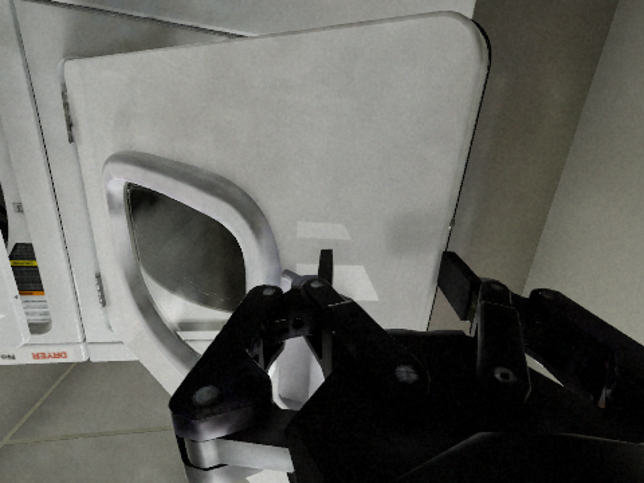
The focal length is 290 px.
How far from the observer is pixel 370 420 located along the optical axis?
68 millimetres

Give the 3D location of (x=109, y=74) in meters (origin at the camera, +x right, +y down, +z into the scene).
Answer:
(-0.245, -0.195, 0.364)

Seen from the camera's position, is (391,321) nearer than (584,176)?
Yes

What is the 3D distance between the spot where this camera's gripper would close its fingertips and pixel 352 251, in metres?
0.026

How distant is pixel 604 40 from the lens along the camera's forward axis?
73.4cm

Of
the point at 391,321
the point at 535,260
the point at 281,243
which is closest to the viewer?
the point at 391,321

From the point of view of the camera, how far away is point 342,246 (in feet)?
0.636

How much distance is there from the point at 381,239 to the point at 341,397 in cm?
11.1

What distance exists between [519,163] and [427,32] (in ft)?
2.882

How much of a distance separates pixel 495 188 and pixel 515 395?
926 mm

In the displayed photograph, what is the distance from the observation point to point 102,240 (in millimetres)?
520

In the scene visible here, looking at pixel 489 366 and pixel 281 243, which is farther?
pixel 281 243

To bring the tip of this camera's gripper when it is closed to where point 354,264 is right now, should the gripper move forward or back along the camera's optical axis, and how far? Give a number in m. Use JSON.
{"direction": "forward", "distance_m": 0.019}

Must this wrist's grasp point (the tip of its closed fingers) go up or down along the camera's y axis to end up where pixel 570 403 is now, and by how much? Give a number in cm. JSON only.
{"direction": "down", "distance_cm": 3.0}

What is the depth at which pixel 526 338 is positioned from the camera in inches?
4.57

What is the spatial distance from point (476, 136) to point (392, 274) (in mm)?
783

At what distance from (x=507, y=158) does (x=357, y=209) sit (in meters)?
0.845

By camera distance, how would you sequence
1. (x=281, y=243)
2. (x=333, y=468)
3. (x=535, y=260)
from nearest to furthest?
(x=333, y=468)
(x=281, y=243)
(x=535, y=260)

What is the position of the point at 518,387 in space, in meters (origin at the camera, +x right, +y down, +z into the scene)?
(0.048, 0.035, 0.068)

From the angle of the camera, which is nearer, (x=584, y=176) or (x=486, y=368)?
(x=486, y=368)

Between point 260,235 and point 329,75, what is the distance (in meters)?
0.122

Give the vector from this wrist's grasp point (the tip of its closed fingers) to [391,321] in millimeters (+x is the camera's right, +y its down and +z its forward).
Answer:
(6, 38, 10)

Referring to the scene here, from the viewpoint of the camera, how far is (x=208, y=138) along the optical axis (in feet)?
0.867

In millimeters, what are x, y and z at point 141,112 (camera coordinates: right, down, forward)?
(-191, -139, 333)

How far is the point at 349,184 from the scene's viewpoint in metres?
0.180

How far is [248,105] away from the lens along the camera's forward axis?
0.223 m

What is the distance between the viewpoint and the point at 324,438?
0.214ft
